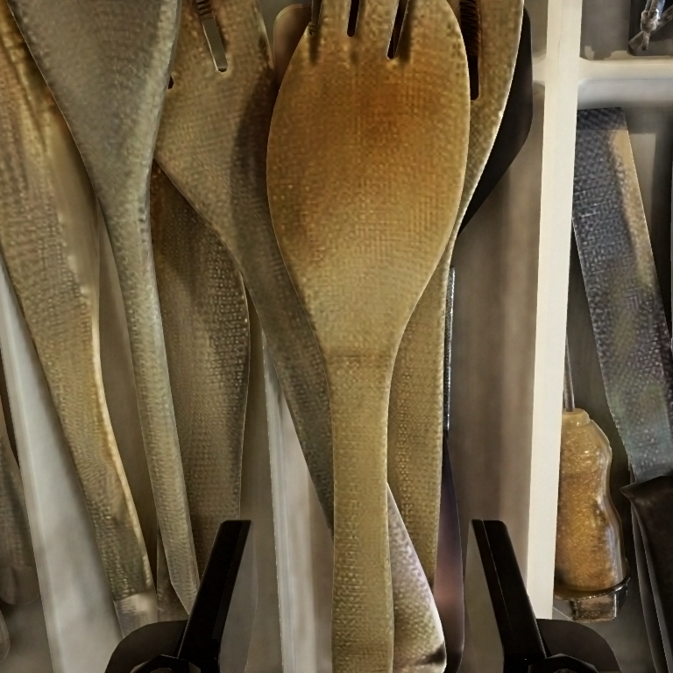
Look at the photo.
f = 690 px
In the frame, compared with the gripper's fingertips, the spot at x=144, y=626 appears lower.
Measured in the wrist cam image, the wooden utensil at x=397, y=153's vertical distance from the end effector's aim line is 7.4 cm up.
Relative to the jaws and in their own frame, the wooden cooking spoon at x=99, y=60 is 7.8 cm to the left, 9.9 cm up and 9.7 cm forward.
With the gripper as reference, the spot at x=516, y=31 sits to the right.
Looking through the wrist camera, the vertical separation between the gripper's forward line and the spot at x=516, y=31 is 10.6 cm up.
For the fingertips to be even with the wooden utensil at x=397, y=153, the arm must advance 7.7 cm.
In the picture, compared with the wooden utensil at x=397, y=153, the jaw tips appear lower.
